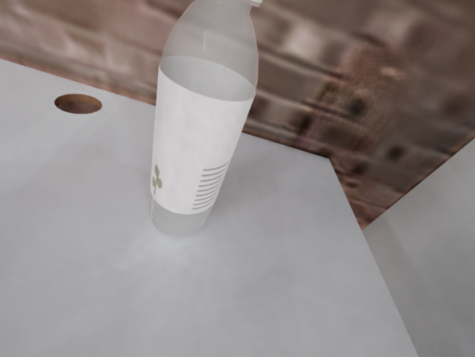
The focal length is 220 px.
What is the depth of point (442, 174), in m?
0.464
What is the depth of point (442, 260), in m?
0.428
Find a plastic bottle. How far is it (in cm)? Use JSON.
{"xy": [215, 87], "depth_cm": 12.7}
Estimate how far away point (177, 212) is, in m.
0.203
